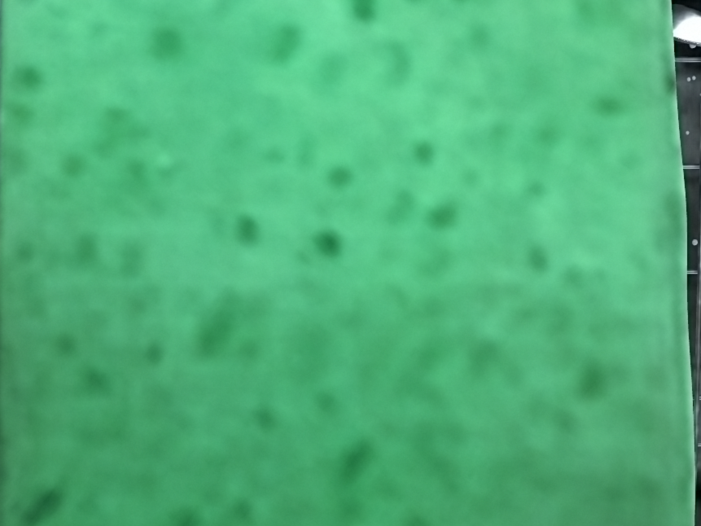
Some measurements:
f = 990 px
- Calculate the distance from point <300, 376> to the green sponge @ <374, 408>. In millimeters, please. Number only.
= 9
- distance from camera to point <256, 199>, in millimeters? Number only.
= 108
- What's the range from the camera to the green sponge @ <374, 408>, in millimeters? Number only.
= 107
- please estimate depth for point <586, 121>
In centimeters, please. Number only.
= 11.2
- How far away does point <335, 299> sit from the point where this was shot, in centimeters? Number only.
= 10.8
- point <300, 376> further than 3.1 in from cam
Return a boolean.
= true
